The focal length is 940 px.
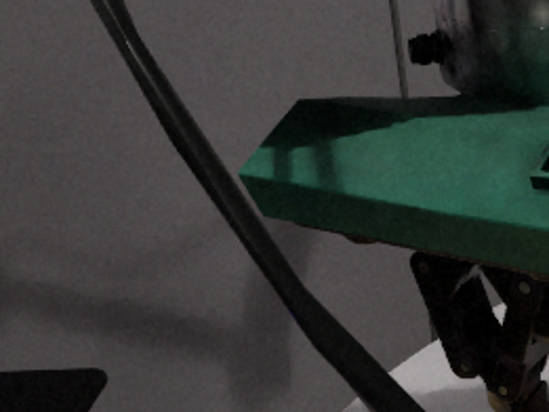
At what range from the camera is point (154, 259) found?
1479 millimetres

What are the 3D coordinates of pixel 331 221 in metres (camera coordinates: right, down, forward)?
(0.016, 0.005, 0.270)

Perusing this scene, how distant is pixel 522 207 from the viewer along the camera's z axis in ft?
0.732

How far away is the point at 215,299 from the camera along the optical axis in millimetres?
1487

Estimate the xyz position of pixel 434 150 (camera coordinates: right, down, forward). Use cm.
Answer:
(4.3, -1.5, 25.3)

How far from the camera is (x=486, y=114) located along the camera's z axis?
0.868ft

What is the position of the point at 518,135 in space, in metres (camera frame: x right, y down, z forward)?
(0.064, -0.019, 0.243)

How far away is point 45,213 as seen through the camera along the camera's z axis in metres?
1.486

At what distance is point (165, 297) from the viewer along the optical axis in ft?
4.940

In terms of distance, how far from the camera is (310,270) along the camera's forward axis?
142.6cm

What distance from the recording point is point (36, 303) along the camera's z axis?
5.132 ft

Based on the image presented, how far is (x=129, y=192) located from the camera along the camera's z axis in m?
1.437

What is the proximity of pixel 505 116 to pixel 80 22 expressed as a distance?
45.04 inches

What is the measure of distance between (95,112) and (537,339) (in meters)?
1.112
